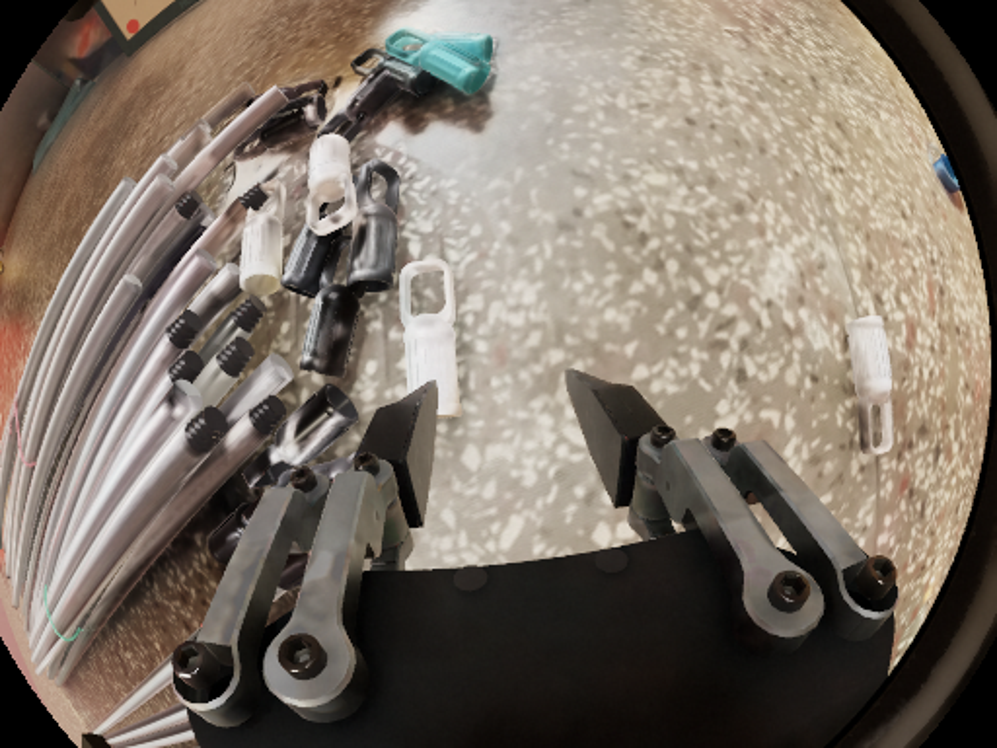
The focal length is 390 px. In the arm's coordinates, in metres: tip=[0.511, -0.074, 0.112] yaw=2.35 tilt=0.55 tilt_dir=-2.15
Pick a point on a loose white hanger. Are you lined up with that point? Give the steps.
Loose white hanger: at (427, 336)
Going straight down, the gripper lands at: (515, 396)
Gap right in the image ≈ -0.038 m
Gap up in the image ≈ 0.031 m
Image right, in the arm's axes = (cos(yaw), sin(yaw)) = (cos(2.35), sin(2.35)) = (-0.703, 0.711)
Image up, in the arm's axes = (-sin(yaw), cos(yaw)) = (-0.711, -0.703)
Move = gap right × image right + gap up × image up = -0.038 × (-0.703, 0.711) + 0.031 × (-0.711, -0.703) = (0.005, -0.049) m
Goal = tip + move = (0.511, -0.074) + (0.005, -0.049) = (0.516, -0.123) m
Distance to move = √(0.005² + (-0.049)²) = 0.049 m
Lined up (within 0.02 m)? 0.049 ≥ 0.02, so no
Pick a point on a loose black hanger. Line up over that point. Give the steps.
Loose black hanger: at (330, 357)
Going straight down, the gripper lands at: (515, 396)
Gap right in the image ≈ -0.095 m
Gap up in the image ≈ 0.028 m
Image right, in the arm's axes = (cos(yaw), sin(yaw)) = (cos(2.35), sin(2.35)) = (-0.703, 0.711)
Image up, in the arm's axes = (-sin(yaw), cos(yaw)) = (-0.711, -0.703)
Move = gap right × image right + gap up × image up = -0.095 × (-0.703, 0.711) + 0.028 × (-0.711, -0.703) = (0.047, -0.087) m
Goal = tip + move = (0.511, -0.074) + (0.047, -0.087) = (0.558, -0.161) m
Distance to move = √(0.047² + (-0.087)²) = 0.099 m
Lined up to begin with (within 0.02 m)? 0.099 ≥ 0.02, so no
